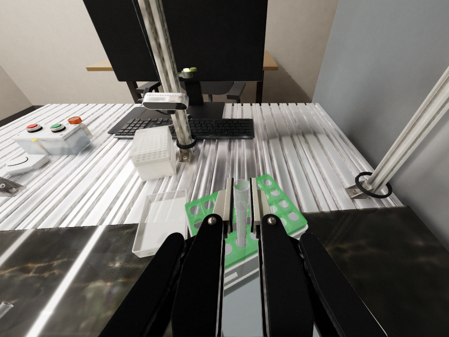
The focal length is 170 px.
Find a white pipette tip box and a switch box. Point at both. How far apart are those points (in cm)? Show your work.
White pipette tip box: at (152, 152), depth ≈ 37.8 cm
Switch box: at (72, 144), depth ≈ 48.4 cm
Difference in the image plane ≈ 28.0 cm
Depth difference = 48.4 - 37.8 = 10.6 cm
Distance = sqrt(difference in the image plane^2 + depth difference^2) = sqrt(28.0^2 + 10.6^2) = 29.9 cm
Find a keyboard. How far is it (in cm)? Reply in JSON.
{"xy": [219, 129], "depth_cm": 56.0}
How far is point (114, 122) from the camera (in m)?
0.663
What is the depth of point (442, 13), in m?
0.308
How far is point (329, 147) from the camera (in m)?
0.522
